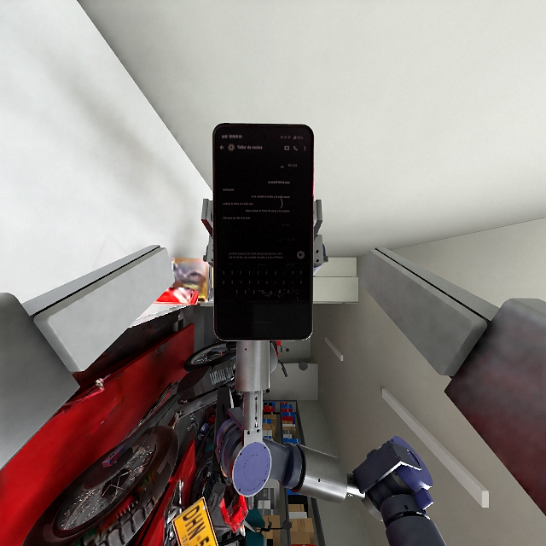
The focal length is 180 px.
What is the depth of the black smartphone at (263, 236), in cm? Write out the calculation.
Actual size ≈ 16.7 cm
Endpoints: (263, 123), (263, 340)
Size in the image = 340 − 123 = 217 px
Depth = focal length × actual size ÷ size in the image = 180 × 16.7 ÷ 217 = 13.9 cm
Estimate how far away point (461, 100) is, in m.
0.353
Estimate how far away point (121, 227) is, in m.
0.277
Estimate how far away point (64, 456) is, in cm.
96.5
